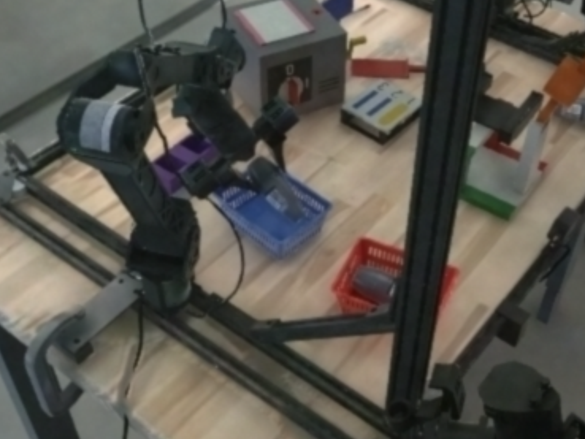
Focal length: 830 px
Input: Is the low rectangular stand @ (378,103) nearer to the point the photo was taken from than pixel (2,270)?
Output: No.
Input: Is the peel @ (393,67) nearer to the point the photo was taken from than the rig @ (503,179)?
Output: No.
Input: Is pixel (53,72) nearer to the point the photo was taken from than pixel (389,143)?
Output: No.
